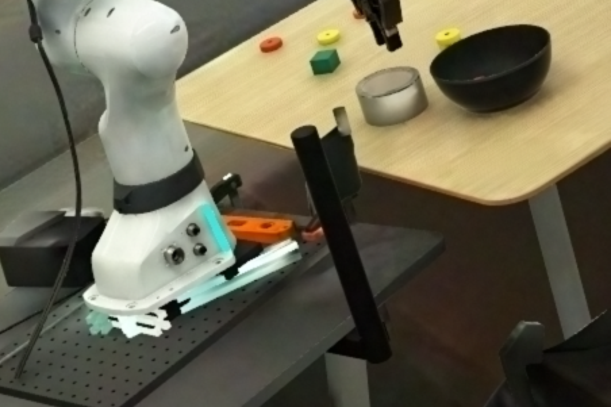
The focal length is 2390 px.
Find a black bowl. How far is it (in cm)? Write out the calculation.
Position in the image: (530, 48)
Opposite edges: (436, 85), (551, 56)
Size in the image = √((551 − 436)² + (85 − 56)²) = 119 px
True size ≈ 15.9 cm
Distance = focal length × true size ÷ size in the image = 2390 × 15.9 ÷ 119 = 319.3 cm
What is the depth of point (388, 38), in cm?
332.0
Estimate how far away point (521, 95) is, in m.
3.24
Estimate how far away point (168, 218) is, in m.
3.15
